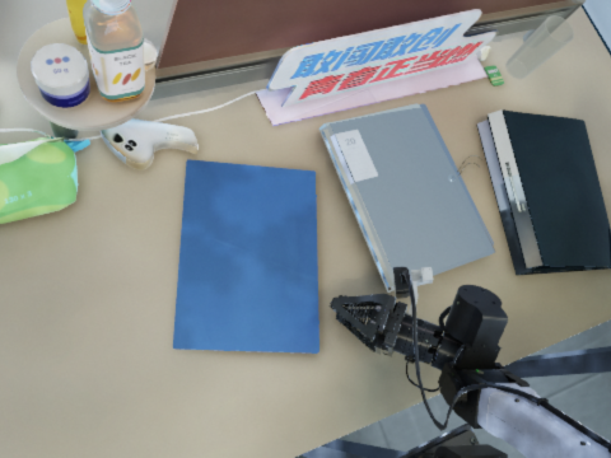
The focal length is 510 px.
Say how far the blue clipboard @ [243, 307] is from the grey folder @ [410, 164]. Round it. 40 centimeters.
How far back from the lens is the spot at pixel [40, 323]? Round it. 70 centimeters.
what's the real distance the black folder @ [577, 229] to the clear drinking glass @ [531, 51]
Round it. 36 centimeters.
